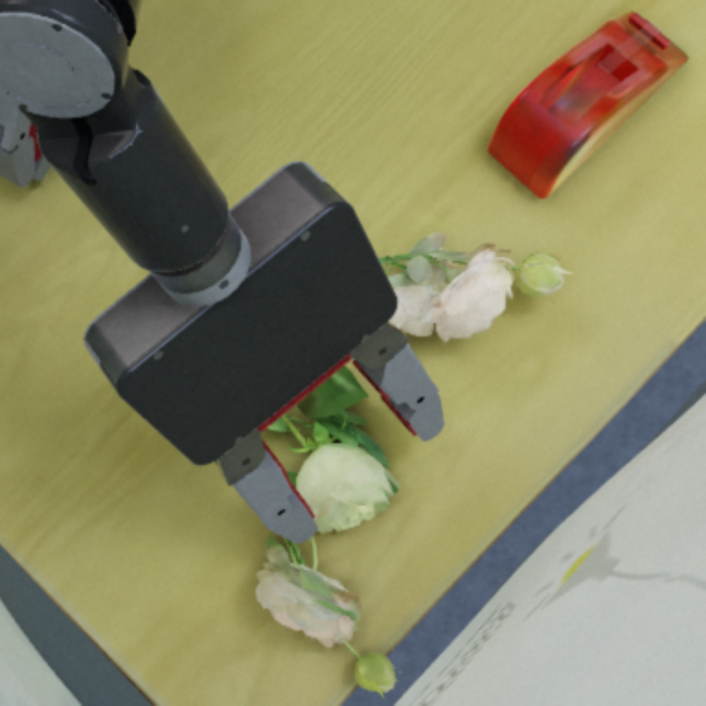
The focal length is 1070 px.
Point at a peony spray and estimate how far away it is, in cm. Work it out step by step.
Position in the image: (300, 600)
Endpoints: (265, 544), (384, 695)
Span in the image = sqrt((384 - 265)^2 + (695 - 544)^2) = 192 px
True span ≈ 12.6 cm
Distance from the camera = focal length * true span / span in the image = 1070 * 12.6 / 192 = 70.2 cm
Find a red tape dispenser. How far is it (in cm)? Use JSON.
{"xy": [569, 135], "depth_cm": 74.2}
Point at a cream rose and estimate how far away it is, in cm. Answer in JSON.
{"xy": [331, 488], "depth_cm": 72.1}
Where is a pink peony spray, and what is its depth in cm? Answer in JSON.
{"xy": [429, 285], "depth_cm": 76.0}
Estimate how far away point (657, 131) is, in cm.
80.5
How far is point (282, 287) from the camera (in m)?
0.524
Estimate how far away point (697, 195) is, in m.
0.792
